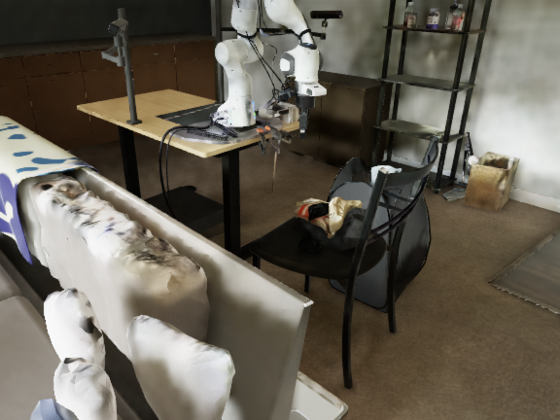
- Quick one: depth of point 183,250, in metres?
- Roughly 1.24 meters.
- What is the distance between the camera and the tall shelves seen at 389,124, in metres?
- Its depth is about 3.66 meters.
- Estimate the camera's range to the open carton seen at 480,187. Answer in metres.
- It's about 3.22 meters away.
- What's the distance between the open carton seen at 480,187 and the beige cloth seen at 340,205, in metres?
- 1.79 meters
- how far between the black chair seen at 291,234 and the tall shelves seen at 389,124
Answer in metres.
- Around 2.09 meters, point to point.
